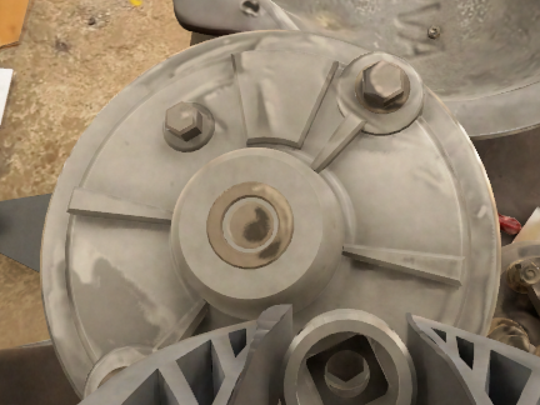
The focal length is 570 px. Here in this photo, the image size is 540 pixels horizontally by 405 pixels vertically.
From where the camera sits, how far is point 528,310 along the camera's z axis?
187mm

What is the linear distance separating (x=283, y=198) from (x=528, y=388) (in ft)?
0.257

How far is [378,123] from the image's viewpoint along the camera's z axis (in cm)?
16.1

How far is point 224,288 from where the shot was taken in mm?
141

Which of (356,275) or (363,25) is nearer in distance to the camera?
(356,275)

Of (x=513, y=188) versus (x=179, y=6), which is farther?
(x=513, y=188)

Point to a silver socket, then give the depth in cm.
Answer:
(384,396), 11.0 cm

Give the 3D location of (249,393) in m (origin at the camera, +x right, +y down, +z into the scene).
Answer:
(-0.003, 0.028, 0.086)

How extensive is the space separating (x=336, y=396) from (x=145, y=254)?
0.075 m

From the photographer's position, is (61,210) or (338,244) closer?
(338,244)

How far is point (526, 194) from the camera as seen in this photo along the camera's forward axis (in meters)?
0.530

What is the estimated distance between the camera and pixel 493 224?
158 mm

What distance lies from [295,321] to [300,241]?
0.026 m

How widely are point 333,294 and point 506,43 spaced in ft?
1.306

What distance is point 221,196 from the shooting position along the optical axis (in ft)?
0.473

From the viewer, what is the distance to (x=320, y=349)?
0.333 ft

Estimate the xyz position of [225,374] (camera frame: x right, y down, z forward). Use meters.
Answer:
(-0.006, 0.024, 0.083)

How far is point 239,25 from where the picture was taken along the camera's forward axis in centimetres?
39.9
